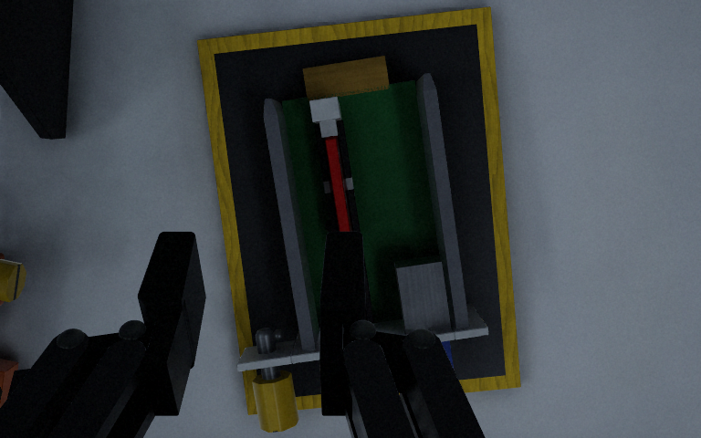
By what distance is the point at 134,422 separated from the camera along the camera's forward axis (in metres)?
0.122

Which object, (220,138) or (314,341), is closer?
(314,341)

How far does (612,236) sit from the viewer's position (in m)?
0.295

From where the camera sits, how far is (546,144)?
29.0 centimetres

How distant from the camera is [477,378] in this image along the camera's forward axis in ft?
0.980

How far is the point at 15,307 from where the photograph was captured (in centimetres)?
30.1

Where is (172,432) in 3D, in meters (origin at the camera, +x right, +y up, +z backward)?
(-0.077, -0.092, -0.309)

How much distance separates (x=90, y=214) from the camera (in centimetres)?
29.5

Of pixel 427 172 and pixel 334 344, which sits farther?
pixel 427 172

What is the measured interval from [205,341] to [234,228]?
0.051m

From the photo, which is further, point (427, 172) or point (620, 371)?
point (620, 371)

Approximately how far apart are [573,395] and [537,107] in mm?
123

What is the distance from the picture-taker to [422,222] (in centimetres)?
28.1

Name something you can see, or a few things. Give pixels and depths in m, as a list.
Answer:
- module (330,151): 0.256 m

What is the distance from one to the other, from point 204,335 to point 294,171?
0.082 m

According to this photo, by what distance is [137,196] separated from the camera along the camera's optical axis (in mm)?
294

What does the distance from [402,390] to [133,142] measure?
0.201 meters

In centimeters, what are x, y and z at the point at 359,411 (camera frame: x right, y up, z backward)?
(0.1, -3.0, -11.1)
